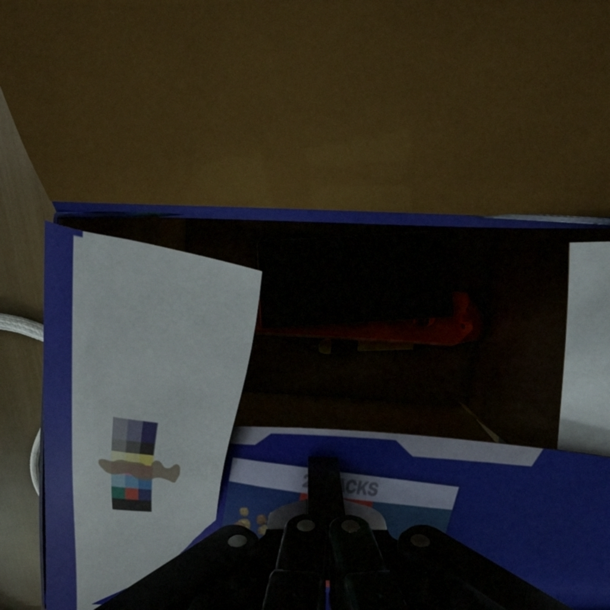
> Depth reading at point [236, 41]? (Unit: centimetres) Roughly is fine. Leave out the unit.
12
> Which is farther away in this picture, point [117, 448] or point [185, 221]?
point [185, 221]
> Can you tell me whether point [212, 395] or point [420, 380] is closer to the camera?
point [212, 395]
